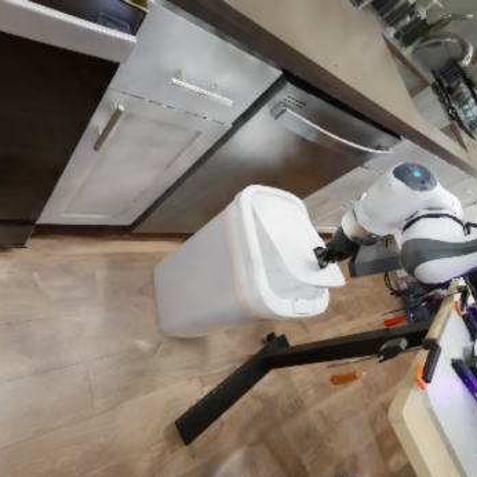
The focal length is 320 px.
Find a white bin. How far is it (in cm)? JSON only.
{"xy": [270, 283], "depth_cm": 113.5}
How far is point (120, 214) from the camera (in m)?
1.059
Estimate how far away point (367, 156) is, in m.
0.958
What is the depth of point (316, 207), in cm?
152.7
